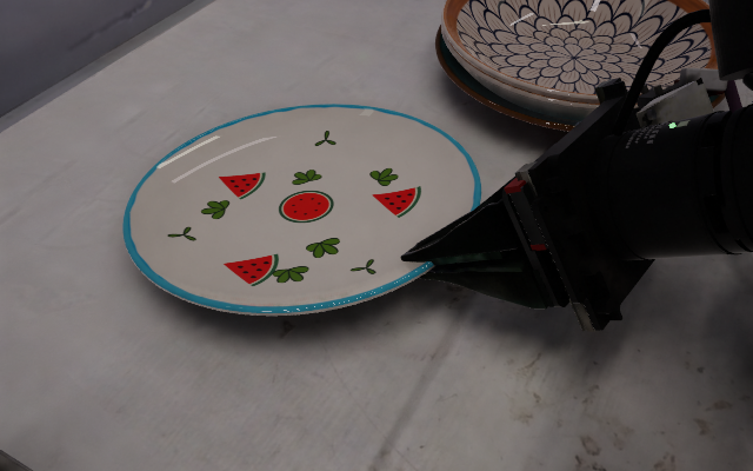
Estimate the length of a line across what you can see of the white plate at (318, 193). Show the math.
Real size: about 20.4 cm
Edge pixels: (123, 235), (480, 184)
Apparent size = sqrt((480 - 123)^2 + (235 - 184)^2) = 361 px
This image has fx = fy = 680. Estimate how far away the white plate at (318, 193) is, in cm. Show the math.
Distance from the camera = focal length * real size / apparent size = 680 * 20.4 / 361 = 38.4 cm
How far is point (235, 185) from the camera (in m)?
0.43
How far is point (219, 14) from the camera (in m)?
0.62
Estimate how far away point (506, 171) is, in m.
0.46
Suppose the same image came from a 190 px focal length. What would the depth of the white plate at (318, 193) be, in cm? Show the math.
Distance from the camera = focal length * real size / apparent size = 190 * 20.4 / 361 = 10.7 cm
